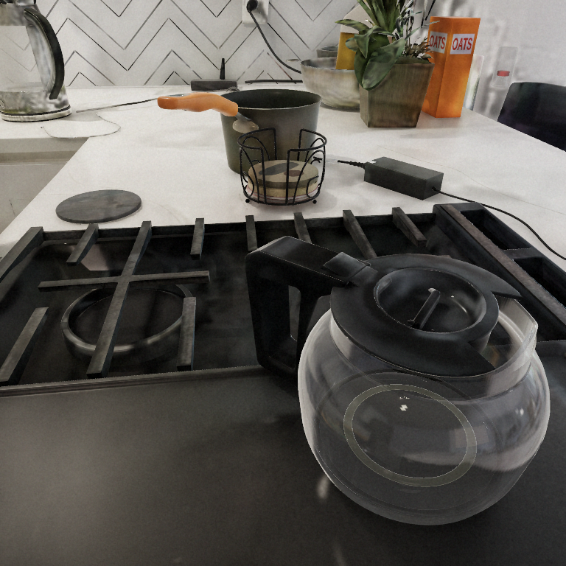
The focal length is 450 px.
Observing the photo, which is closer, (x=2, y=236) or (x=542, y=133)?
(x=2, y=236)

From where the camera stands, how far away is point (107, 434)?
268 mm

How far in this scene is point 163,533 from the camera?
0.22m

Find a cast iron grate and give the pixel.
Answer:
[27, 242]

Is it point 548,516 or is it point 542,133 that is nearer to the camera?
point 548,516

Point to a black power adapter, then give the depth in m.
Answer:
[394, 177], 0.669 m

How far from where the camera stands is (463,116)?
1.13m

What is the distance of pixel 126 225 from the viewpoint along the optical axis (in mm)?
574

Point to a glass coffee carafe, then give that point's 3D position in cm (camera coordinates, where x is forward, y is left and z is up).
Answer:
(417,447), at (18.1, -5.4, -6.6)

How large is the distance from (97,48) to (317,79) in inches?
29.83

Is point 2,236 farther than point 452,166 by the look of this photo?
No

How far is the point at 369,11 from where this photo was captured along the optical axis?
39.57 inches

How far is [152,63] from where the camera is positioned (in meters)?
1.45

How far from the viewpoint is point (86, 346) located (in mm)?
384

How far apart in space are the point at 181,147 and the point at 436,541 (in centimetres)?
81.5

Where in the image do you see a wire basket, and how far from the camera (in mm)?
(275, 147), 674 mm

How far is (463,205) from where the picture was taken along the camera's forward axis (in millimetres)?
555

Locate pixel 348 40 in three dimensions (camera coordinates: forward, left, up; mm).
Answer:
(1054, -155, 568)

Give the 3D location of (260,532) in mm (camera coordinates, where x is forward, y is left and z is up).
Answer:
(218, 11, -121)

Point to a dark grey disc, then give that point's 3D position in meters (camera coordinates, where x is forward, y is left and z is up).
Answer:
(96, 203), at (0.619, 0.256, 0.110)

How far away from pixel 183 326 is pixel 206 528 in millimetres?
161

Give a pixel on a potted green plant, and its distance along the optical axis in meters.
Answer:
[392,84], 0.961 meters

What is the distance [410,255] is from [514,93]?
140.1 centimetres
